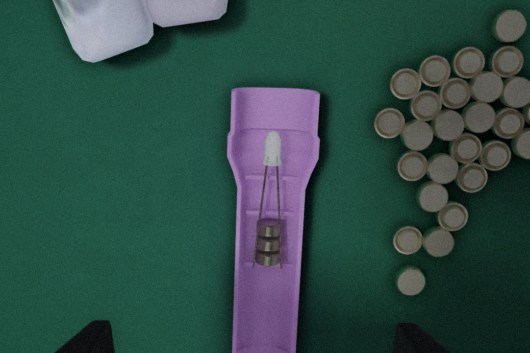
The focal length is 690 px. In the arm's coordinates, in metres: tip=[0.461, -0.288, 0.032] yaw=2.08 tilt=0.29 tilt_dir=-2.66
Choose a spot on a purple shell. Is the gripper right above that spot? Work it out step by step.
Purple shell: pixel (270, 183)
Spot straight below the gripper: (249, 238)
Gap right in the image ≈ 0.006 m
Gap up in the image ≈ 0.015 m
Image right, in the arm's axes = (cos(yaw), sin(yaw)) = (cos(2.08), sin(2.08)) = (-0.487, 0.873)
Image up, in the arm's axes = (-sin(yaw), cos(yaw)) = (-0.873, -0.487)
Move = gap right · image right + gap up · image up = 0.006 · (-0.487, 0.873) + 0.015 · (-0.873, -0.487) = (-0.016, -0.002) m
Target = tip + move = (0.461, -0.288) + (-0.016, -0.002) = (0.445, -0.290) m
Length of the move = √((-0.016)² + (-0.002)²) = 0.016 m
Lined up (within 0.02 m)? 0.016 < 0.02, so yes
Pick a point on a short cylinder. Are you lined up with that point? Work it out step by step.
Short cylinder: pixel (502, 28)
Spot straight below the gripper: (249, 238)
Gap right in the image ≈ 0.062 m
Gap up in the image ≈ 0.054 m
Image right, in the arm's axes = (cos(yaw), sin(yaw)) = (cos(2.08), sin(2.08)) = (-0.487, 0.873)
Image up, in the arm's axes = (-sin(yaw), cos(yaw)) = (-0.873, -0.487)
Move = gap right · image right + gap up · image up = 0.062 · (-0.487, 0.873) + 0.054 · (-0.873, -0.487) = (-0.077, 0.028) m
Target = tip + move = (0.461, -0.288) + (-0.077, 0.028) = (0.384, -0.260) m
Length of the move = √((-0.077)² + 0.028²) = 0.082 m
Lined up (within 0.02 m)? 0.082 ≥ 0.02, so no
